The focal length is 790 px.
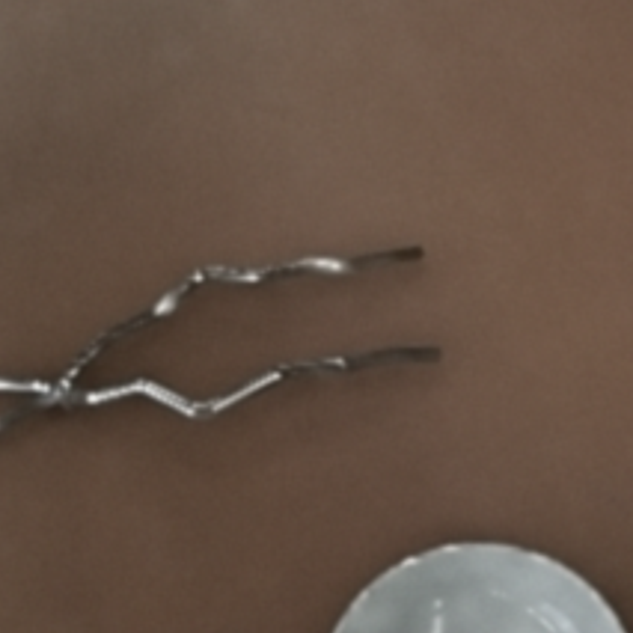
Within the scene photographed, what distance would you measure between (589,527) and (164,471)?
0.392ft

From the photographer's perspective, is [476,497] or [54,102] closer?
[476,497]

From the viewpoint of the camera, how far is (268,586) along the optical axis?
195mm

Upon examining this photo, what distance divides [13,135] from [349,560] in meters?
0.261

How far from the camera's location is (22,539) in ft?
0.713

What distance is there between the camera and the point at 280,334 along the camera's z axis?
0.244 meters

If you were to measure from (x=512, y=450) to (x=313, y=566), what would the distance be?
0.203 feet

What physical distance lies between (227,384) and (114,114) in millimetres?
164

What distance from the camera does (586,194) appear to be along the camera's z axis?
25.8 centimetres

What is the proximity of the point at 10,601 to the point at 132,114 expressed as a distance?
8.35 inches

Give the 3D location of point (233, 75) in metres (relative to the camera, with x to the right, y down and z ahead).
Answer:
(-0.039, -0.106, 0.340)

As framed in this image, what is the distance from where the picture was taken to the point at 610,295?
0.230 m

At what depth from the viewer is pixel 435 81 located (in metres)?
0.312

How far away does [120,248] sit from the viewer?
11.15 inches

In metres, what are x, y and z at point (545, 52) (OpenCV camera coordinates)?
(0.094, -0.115, 0.315)

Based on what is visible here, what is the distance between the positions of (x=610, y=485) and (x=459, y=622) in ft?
0.182

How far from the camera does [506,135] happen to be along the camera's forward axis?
284mm

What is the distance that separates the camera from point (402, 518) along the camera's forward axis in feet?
0.654

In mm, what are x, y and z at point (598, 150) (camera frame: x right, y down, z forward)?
(102, -63, 271)
